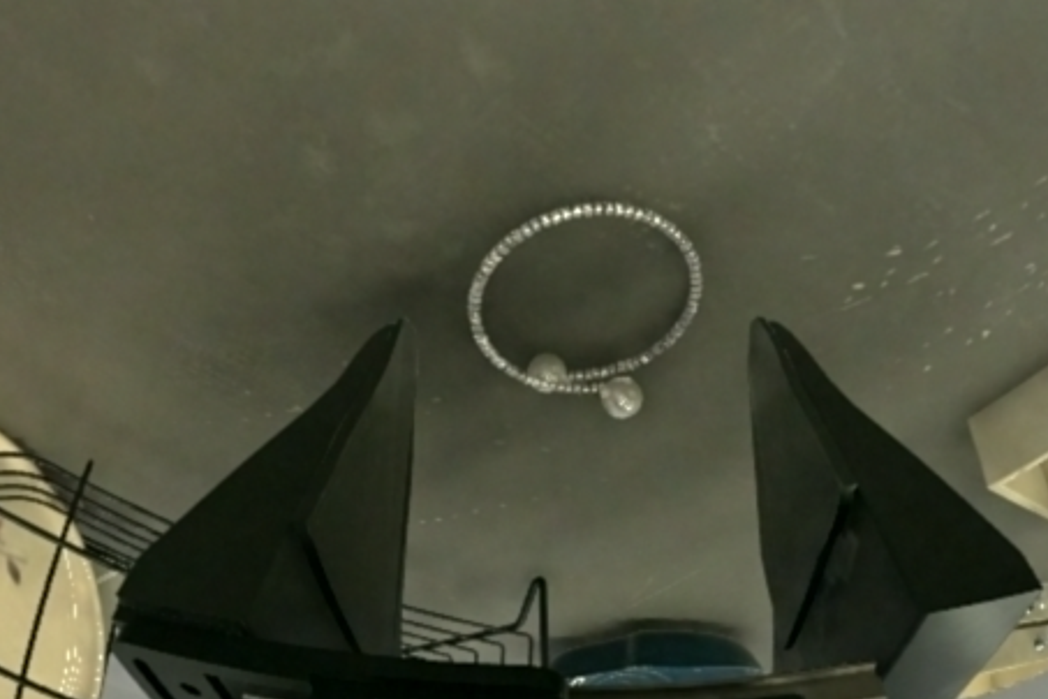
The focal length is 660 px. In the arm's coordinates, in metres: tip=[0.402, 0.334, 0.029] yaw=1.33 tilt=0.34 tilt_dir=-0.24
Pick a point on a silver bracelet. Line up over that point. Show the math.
Silver bracelet: at (614, 394)
Going straight down, the gripper lands at: (581, 294)
Gap right in the picture ≈ 0.008 m
Gap up in the picture ≈ -0.022 m
Picture right, in the arm's axes = (cos(yaw), sin(yaw)) = (cos(1.33), sin(1.33)) = (0.238, 0.971)
Picture up, in the arm's axes = (-sin(yaw), cos(yaw)) = (-0.971, 0.238)
Move = gap right · picture right + gap up · picture up = 0.008 · (0.238, 0.971) + (-0.022) · (-0.971, 0.238) = (0.023, 0.003) m
New position = tip + move = (0.402, 0.334) + (0.023, 0.003) = (0.425, 0.337) m
Length of the move = √(0.023² + 0.003²) = 0.023 m
Lined up to begin with (within 0.02 m)? 0.023 ≥ 0.02, so no
